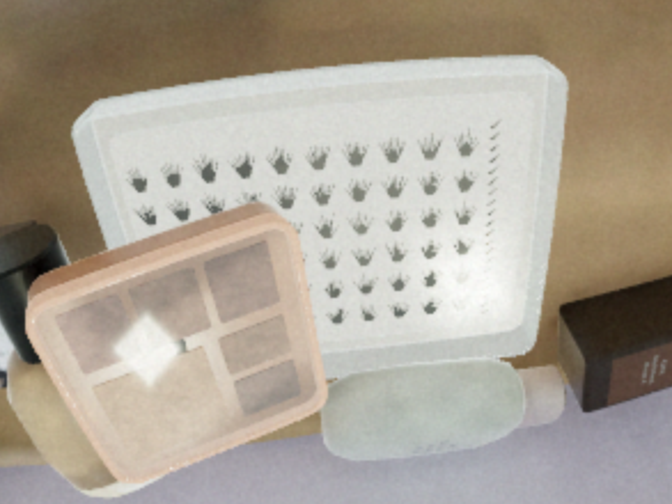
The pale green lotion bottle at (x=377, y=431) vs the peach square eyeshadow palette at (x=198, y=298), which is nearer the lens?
the peach square eyeshadow palette
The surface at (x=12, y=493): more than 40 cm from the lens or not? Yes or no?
no
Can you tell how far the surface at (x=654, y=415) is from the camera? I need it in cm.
about 20.2 cm
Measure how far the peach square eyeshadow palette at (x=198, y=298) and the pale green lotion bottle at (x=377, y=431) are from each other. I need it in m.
about 0.071 m
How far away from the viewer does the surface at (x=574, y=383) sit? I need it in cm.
about 19.4 cm
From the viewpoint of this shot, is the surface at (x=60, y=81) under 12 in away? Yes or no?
yes
